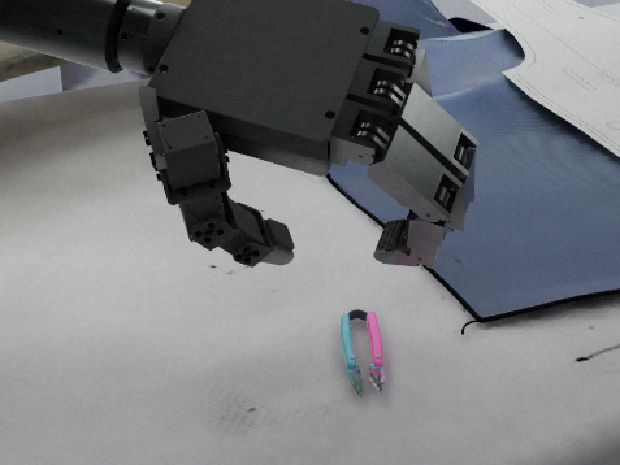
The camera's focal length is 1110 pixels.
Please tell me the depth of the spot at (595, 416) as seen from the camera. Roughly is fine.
approximately 64 cm
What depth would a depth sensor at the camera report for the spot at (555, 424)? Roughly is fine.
approximately 63 cm
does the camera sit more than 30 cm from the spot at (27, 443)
yes
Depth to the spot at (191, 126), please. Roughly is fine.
approximately 57 cm
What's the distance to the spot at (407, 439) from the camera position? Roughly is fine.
approximately 62 cm
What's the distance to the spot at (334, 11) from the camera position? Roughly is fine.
approximately 61 cm
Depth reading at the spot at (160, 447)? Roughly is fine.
approximately 62 cm
